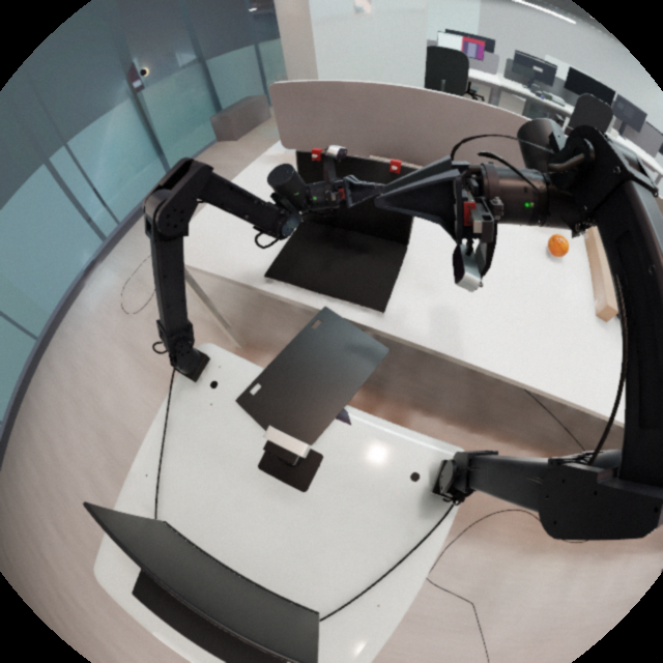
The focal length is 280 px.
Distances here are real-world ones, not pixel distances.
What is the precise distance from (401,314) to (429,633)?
4.847 feet

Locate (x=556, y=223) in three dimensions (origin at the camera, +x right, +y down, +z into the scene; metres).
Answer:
(0.209, -0.100, 0.189)

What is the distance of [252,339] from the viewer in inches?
58.88

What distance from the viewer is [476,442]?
114.2 centimetres

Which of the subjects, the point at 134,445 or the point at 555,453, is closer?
the point at 555,453

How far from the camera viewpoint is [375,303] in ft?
2.107

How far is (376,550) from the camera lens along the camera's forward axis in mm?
413

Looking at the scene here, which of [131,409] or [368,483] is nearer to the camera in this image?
[368,483]

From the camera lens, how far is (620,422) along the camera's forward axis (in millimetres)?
441

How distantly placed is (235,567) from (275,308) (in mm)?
1326

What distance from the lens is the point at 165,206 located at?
12.09 inches

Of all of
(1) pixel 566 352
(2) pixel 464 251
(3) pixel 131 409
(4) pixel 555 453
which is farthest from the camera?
(3) pixel 131 409

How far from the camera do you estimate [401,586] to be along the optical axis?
369 millimetres

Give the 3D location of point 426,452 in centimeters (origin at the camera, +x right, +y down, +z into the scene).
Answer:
(18.5, 23.5, 49.5)

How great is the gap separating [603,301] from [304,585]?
1.045m

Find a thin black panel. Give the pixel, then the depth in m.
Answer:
(322, 380), 0.577 m

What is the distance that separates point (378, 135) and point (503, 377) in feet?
2.918

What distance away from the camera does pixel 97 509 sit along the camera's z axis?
0.838 ft
